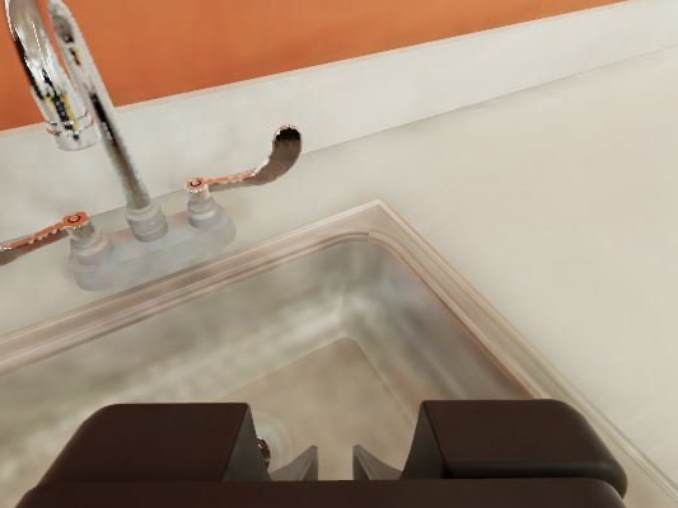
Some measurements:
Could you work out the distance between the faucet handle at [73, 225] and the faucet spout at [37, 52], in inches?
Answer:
roughly 6.9 inches
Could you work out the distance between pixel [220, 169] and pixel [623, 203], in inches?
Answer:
roughly 18.7 inches
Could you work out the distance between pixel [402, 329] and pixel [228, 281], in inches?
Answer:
roughly 7.6 inches
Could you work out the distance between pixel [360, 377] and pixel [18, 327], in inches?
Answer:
roughly 12.4 inches
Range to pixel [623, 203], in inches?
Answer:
roughly 18.2 inches
